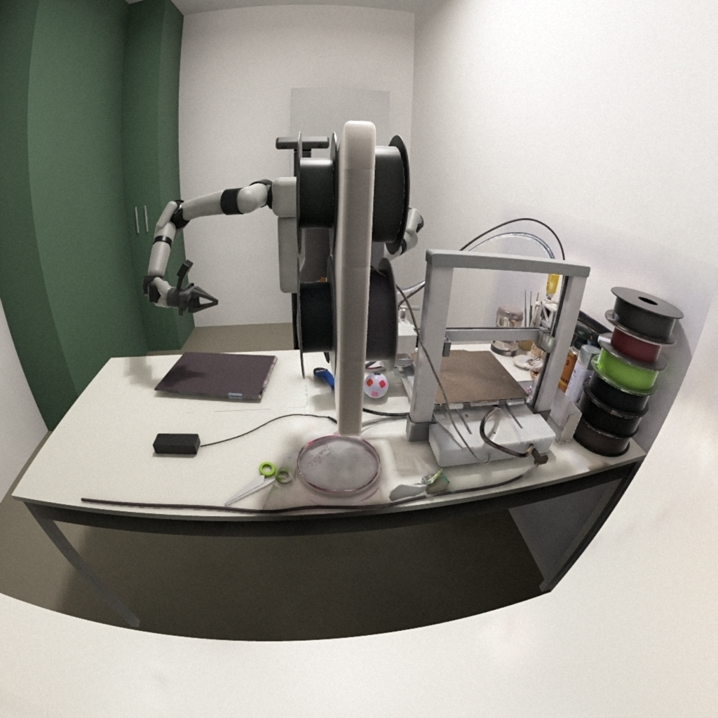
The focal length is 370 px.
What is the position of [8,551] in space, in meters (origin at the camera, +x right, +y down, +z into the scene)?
(-1.641, 0.902, 1.000)

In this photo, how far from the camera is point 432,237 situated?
7.984 ft

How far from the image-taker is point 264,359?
3.700 ft

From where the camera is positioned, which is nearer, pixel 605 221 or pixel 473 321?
pixel 605 221

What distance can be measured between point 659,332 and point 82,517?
1.34m

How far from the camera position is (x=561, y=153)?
1.02 metres

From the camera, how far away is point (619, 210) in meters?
0.82

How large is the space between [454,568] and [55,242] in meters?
2.47

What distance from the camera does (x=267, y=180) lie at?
1.16 metres

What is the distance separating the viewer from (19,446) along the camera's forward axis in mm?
1468

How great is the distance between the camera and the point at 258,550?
4.327 ft

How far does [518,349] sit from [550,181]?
645 mm

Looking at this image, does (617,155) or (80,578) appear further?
(80,578)

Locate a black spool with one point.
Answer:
(616, 446)

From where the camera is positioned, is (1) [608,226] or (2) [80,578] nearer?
(1) [608,226]

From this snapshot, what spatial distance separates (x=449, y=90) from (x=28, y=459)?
11.253 ft

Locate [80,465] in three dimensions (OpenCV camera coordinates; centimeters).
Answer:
(-66.3, 25.4, 68.0)

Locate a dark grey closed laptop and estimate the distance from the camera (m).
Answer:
[243,373], 1.049 m

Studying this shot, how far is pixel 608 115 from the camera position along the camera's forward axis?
0.76m
